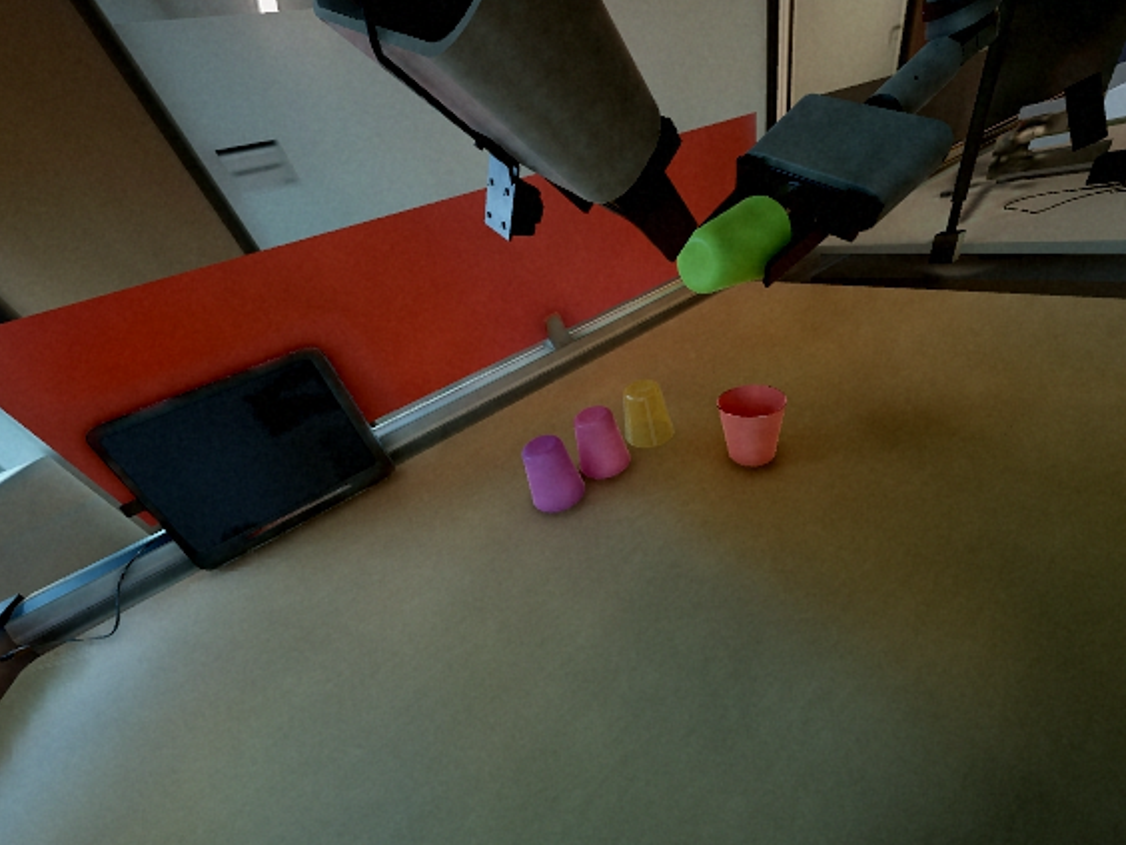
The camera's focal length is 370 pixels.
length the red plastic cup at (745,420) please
~10.0 cm.
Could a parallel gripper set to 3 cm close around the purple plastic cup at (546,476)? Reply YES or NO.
NO.
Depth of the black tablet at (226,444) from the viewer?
~56.4 cm.
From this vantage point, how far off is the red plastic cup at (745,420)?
~42.0 cm.
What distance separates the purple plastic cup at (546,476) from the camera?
~46.7 cm.
